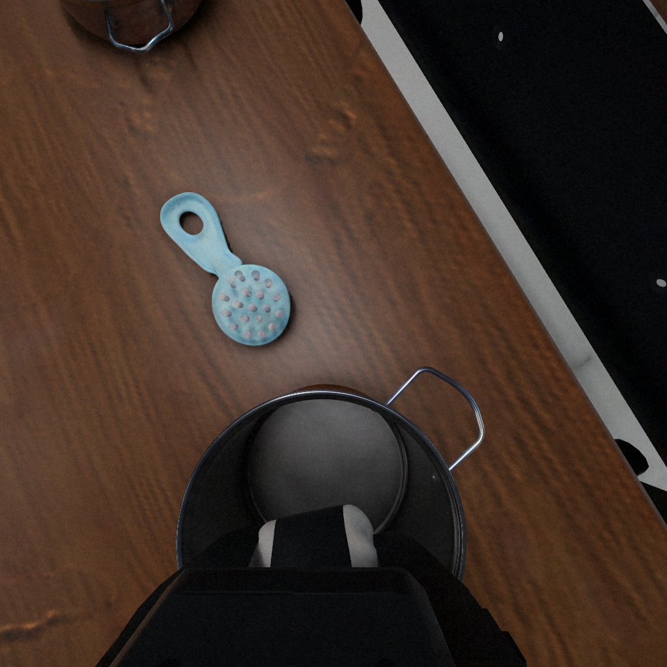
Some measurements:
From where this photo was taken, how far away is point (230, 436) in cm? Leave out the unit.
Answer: 10.6
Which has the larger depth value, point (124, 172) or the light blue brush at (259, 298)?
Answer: point (124, 172)
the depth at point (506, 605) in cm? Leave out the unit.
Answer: 16.3
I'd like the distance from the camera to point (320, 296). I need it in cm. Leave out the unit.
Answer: 17.8
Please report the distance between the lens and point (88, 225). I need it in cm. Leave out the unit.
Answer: 18.1
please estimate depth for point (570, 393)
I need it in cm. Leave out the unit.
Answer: 17.4
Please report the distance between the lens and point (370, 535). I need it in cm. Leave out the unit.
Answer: 8.8
